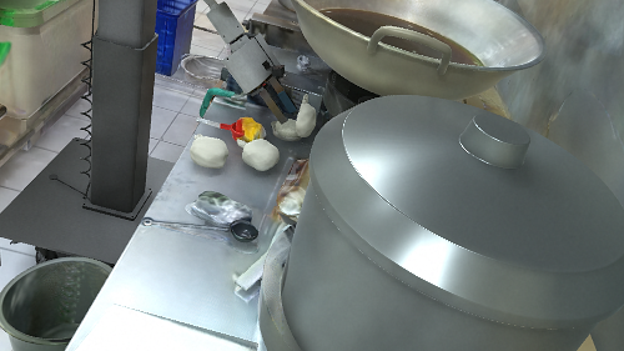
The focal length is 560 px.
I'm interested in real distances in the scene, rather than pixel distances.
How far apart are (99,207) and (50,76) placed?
0.869 meters

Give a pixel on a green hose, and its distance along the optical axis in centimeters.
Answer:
[205,105], 140.7 centimeters

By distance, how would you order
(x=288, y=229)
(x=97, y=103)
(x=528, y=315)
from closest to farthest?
(x=528, y=315) → (x=288, y=229) → (x=97, y=103)

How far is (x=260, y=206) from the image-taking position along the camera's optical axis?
1080 millimetres

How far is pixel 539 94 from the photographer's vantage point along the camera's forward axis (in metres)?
1.578

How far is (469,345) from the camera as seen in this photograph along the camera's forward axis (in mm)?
573

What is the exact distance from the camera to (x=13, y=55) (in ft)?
6.862

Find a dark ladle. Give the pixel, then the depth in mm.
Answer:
(241,230), 1003 mm

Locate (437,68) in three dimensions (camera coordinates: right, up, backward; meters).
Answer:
(0.233, 0.199, -1.035)

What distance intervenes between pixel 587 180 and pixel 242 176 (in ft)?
2.163

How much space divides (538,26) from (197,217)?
1.280 meters

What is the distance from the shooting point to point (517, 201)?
0.605m

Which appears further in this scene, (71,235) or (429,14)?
(71,235)

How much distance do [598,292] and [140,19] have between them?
127.5cm

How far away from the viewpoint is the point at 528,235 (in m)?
0.571

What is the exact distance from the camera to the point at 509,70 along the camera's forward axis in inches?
41.77

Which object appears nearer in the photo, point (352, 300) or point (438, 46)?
point (352, 300)

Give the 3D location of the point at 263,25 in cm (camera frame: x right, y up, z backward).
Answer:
(-14.9, 46.3, -172.2)

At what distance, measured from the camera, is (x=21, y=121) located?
2316 mm
